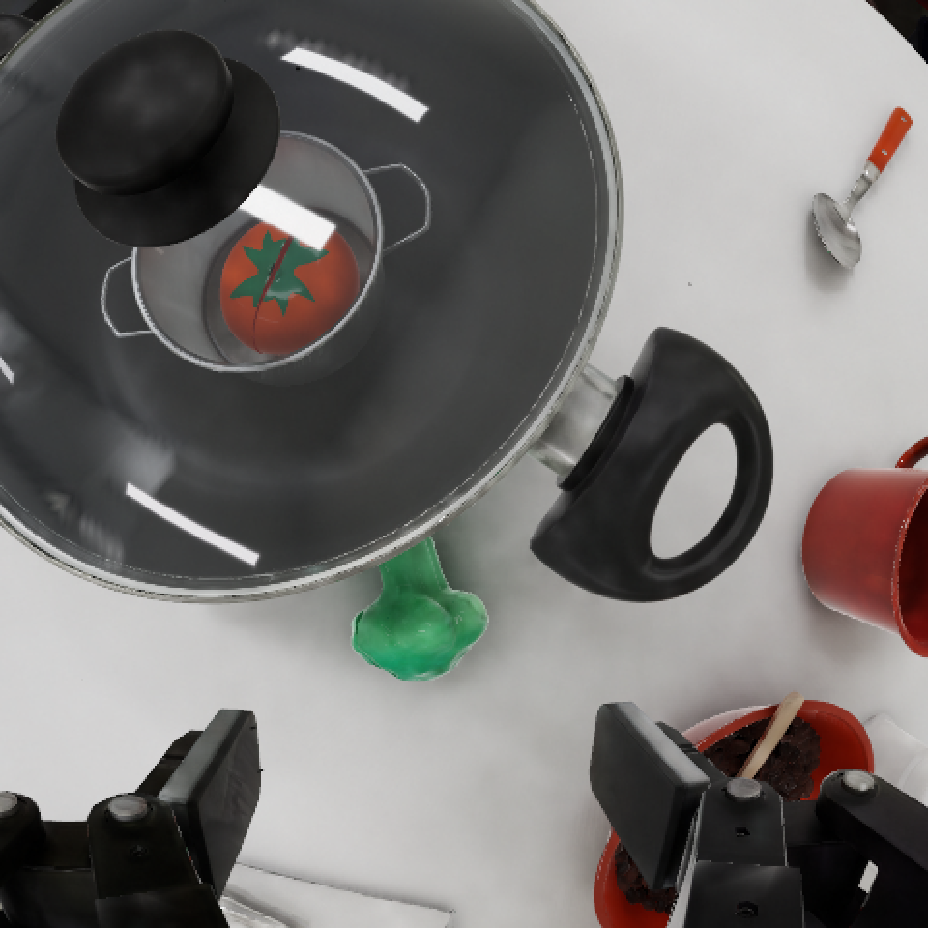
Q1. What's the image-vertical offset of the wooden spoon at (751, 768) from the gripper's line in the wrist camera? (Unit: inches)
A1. Down by 3.5 inches

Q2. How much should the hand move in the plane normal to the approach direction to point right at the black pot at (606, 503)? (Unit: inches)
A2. Right by 2.0 inches; up by 1.8 inches

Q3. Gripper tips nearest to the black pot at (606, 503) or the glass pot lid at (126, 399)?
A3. The black pot

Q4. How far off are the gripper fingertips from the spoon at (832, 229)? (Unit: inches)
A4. Approximately 13.1 inches

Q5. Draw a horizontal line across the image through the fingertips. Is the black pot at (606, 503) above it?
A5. Yes

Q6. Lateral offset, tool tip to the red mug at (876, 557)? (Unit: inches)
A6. Right by 7.9 inches

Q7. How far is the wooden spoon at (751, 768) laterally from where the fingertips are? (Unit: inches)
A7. Right by 6.4 inches

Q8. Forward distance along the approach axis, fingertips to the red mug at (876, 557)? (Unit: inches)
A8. Approximately 2.9 inches

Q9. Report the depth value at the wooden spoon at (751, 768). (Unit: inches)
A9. Approximately 8.3 inches

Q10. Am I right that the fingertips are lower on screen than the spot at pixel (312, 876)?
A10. No

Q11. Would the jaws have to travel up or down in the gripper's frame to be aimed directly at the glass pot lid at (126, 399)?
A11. Up

